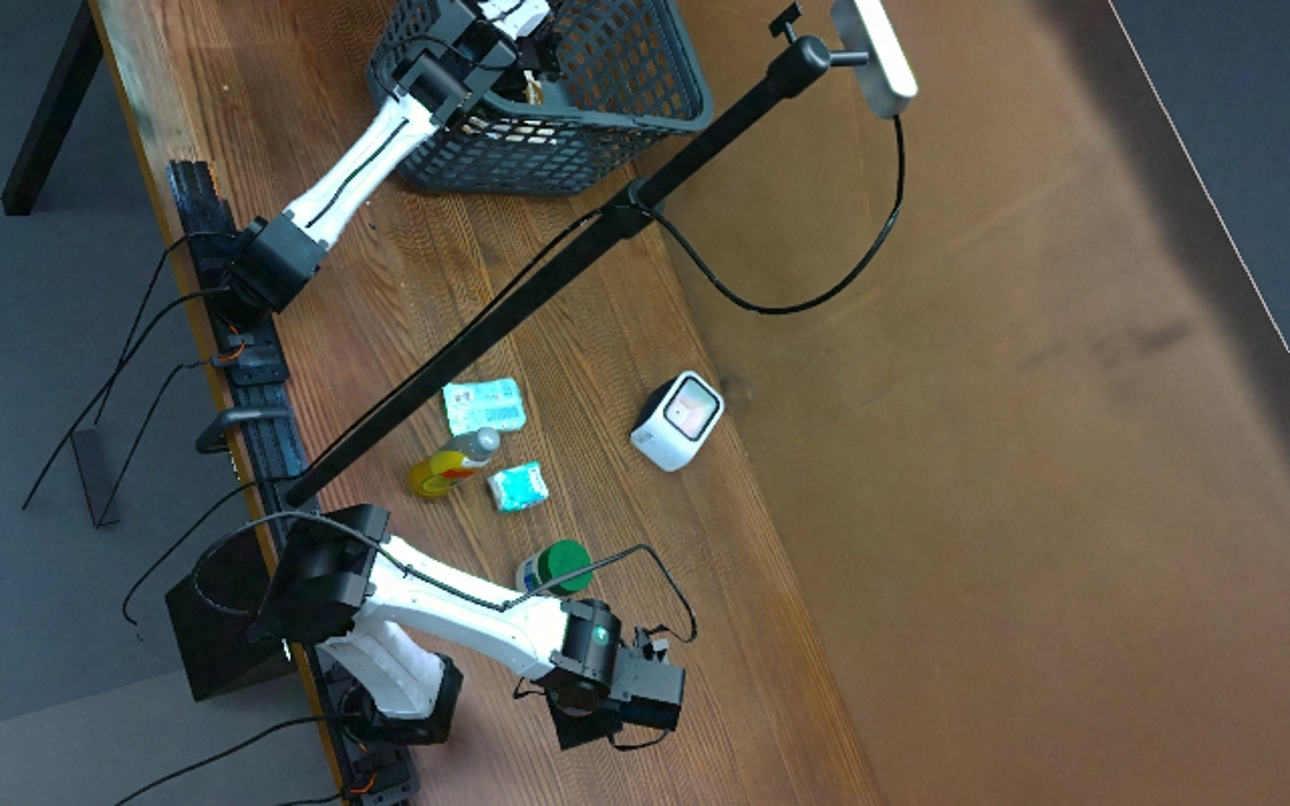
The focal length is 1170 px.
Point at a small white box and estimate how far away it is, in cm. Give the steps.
Location: (688, 410)
Edge pixels: (647, 456), (705, 383)
Apparent size = √((705 − 647)² + (456 − 383)²) = 93 px
Physical size ≈ 13.9 cm
Depth = focal length × physical size ÷ apparent size = 1170 × 13.9 ÷ 93 = 174.9 cm
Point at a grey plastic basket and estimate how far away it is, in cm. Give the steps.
Location: (563, 164)
Edge pixels: (408, 181), (688, 35)
Apparent size = √((688 − 408)² + (181 − 35)²) = 316 px
Physical size ≈ 46.6 cm
Depth = focal length × physical size ÷ apparent size = 1170 × 46.6 ÷ 316 = 172.5 cm
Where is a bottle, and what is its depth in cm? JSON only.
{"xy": [426, 482], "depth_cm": 144.0}
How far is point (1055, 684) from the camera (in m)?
1.524
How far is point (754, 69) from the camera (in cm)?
176.2
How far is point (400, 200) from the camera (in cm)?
164.5
